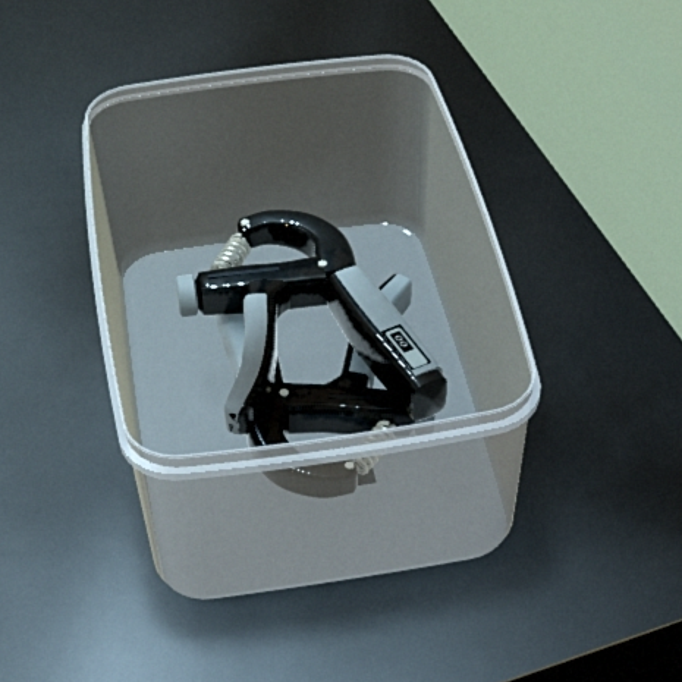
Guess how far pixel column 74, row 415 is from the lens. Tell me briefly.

I'd estimate 89.2 cm.

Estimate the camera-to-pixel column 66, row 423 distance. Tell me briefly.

The camera is 88.9 cm from pixel column 66, row 423.

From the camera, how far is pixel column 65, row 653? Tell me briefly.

78.9 cm, roughly.

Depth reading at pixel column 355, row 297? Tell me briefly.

It's about 87.2 cm away.

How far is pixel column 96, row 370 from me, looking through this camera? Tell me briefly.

That's 91.5 cm.

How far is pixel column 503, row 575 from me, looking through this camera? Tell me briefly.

Around 81.3 cm.

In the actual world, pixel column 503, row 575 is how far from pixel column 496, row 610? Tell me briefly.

My estimate is 2.1 cm.

